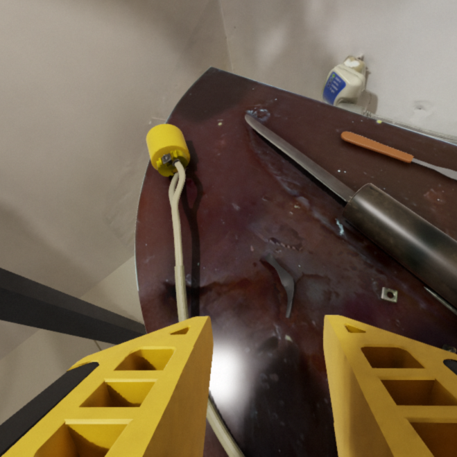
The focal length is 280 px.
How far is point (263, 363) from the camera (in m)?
0.160
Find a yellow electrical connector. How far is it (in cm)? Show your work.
Position in the image: (164, 139)
Opposite edges: (149, 155), (185, 143)
Span in the image = √((185 − 149)² + (155 − 143)²) = 38 px
True span ≈ 3.0 cm
Distance = focal length × true span ÷ span in the image = 280 × 3.0 ÷ 38 = 22.1 cm
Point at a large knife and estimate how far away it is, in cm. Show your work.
Position in the image: (389, 224)
Opposite edges: (376, 244), (403, 205)
Span in the image = √((403 − 376)² + (244 − 205)²) = 47 px
True span ≈ 2.9 cm
Distance = focal length × true span ÷ span in the image = 280 × 2.9 ÷ 47 = 17.3 cm
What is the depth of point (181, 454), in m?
0.055
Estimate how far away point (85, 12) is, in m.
0.434
